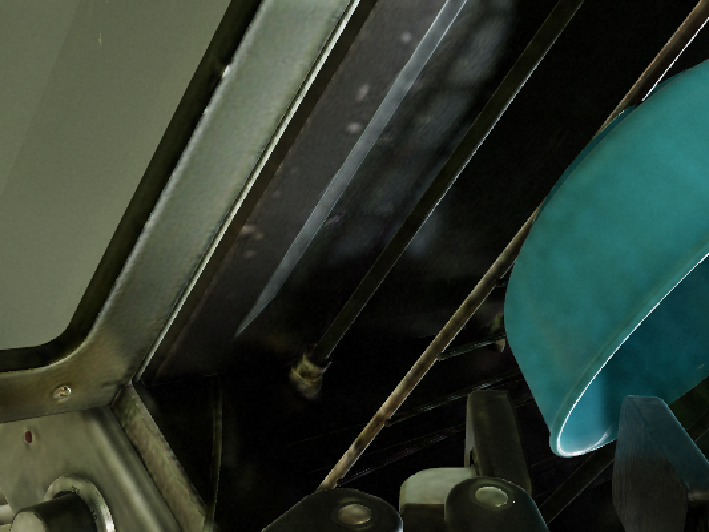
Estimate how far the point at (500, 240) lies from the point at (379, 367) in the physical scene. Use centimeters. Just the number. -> 8.2
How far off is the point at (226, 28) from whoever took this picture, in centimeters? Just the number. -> 22.8
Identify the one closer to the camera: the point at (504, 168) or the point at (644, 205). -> point at (644, 205)
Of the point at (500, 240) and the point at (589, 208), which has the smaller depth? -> point at (589, 208)
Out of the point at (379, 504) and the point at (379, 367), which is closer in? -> point at (379, 504)
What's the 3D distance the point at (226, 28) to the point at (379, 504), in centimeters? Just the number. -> 14.6
